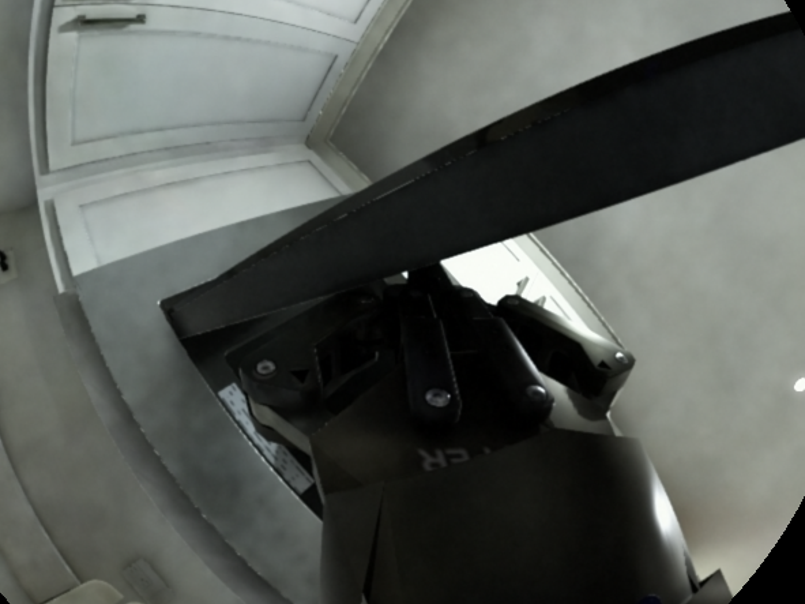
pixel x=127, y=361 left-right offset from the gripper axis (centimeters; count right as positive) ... -24.0
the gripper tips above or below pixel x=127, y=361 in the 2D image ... above
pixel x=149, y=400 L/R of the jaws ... left
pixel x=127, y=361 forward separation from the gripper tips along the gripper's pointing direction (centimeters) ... 3.0
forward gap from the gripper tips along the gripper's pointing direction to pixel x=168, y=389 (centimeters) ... 2.7
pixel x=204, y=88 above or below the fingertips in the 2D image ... above
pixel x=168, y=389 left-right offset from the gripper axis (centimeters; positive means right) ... -20.1
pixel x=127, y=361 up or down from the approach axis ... down
